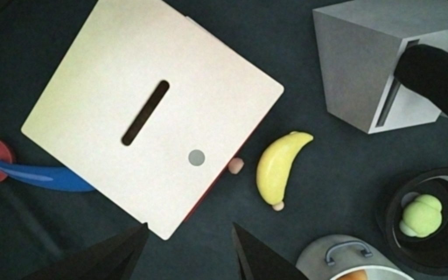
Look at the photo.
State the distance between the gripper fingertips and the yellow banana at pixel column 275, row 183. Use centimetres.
11.6 cm away.

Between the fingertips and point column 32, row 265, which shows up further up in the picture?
In the picture, the fingertips appear further up.

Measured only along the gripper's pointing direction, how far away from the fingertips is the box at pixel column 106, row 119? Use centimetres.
5.4 cm.

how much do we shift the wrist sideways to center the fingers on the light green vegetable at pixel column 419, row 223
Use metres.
About 0.224 m to the right.

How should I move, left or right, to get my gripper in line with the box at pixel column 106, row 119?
Should be left.

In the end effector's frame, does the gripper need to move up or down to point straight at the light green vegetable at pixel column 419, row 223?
For pointing at the light green vegetable at pixel column 419, row 223, the required vertical shift in the gripper frame is down.

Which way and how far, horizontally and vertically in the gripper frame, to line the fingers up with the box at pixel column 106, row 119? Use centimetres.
To line the gripper up with the box at pixel column 106, row 119 in its own frame, it should move 6.9 cm to the left and 5.3 cm up.

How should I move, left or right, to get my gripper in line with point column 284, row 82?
My answer: right.

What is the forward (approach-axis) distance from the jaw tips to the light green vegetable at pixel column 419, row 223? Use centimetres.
6.9 cm ahead.

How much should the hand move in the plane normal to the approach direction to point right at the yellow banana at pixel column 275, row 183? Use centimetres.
Shift 7.5 cm to the right and 2.6 cm down.

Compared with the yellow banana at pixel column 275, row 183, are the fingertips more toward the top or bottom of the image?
The fingertips are closer to the bottom edge than the yellow banana at pixel column 275, row 183.

